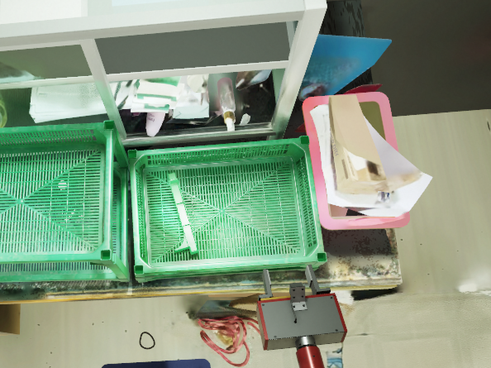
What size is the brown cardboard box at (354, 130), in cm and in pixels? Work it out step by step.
Real span ≈ 19.7 cm
Endpoints: (350, 95), (362, 188)
Apparent span = sqrt((362 - 350)^2 + (188 - 95)^2) = 94 px
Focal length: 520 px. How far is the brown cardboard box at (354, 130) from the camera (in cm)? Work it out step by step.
Distance from the camera = focal length * real span / apparent span = 520 * 19.7 / 94 = 109.0 cm
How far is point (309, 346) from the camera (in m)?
0.934
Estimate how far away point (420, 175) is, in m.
1.128
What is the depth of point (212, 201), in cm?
121.6
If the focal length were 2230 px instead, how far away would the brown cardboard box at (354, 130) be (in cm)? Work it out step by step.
Distance from the camera = focal length * real span / apparent span = 2230 * 19.7 / 94 = 467.4 cm
